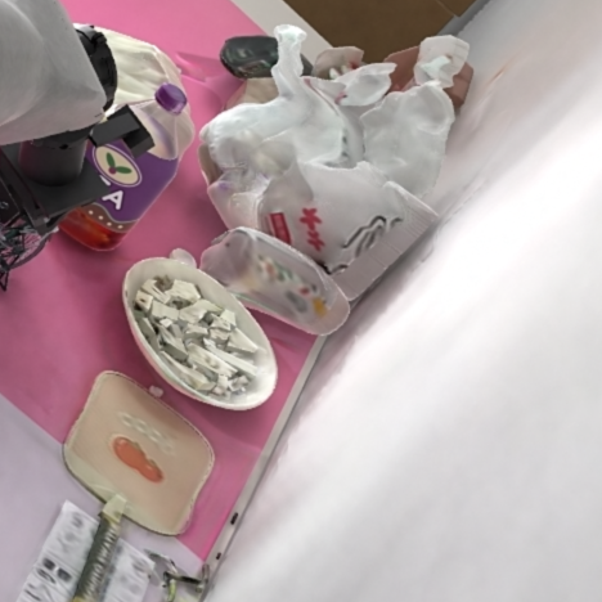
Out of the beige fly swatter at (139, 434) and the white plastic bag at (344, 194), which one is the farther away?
white plastic bag

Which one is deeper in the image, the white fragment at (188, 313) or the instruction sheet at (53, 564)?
white fragment

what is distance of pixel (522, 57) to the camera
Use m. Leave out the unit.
2.08

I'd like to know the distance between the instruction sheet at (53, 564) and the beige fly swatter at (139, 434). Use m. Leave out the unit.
0.21

